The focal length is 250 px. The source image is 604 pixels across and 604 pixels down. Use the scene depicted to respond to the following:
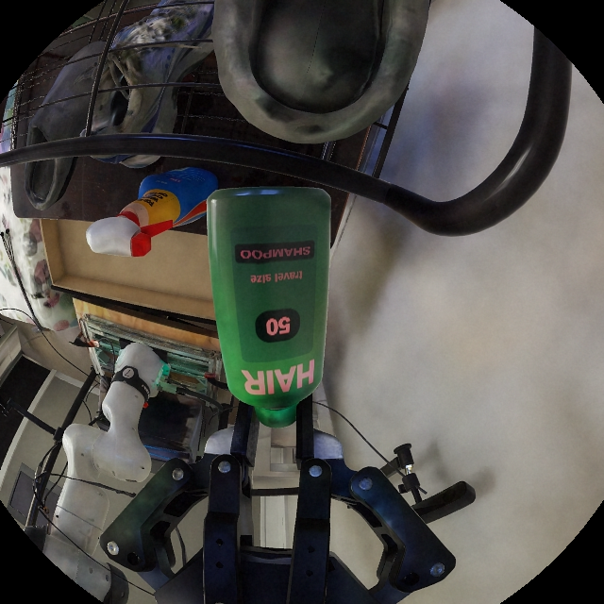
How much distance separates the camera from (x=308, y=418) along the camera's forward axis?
3.86 inches

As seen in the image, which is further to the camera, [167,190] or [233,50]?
[167,190]

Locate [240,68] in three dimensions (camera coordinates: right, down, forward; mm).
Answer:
(-23, -89, 63)

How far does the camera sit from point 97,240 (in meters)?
0.173

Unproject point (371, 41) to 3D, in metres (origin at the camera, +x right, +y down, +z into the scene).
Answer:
(0.031, -0.114, 0.063)

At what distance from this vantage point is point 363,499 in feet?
0.219

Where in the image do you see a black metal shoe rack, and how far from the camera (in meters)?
[534, 158], 0.037 meters

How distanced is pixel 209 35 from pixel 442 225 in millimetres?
305

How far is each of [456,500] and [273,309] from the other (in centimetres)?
35.0

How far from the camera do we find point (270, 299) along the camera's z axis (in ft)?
0.248

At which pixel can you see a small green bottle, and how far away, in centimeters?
(257, 310), 7.6 centimeters

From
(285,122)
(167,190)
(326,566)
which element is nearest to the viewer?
(326,566)

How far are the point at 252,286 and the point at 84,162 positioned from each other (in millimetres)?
584

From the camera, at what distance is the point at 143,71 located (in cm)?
11.8

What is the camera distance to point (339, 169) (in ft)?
0.385

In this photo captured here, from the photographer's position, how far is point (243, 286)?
0.072 m

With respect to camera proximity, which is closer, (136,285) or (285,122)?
(285,122)

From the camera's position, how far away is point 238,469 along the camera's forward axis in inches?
3.02
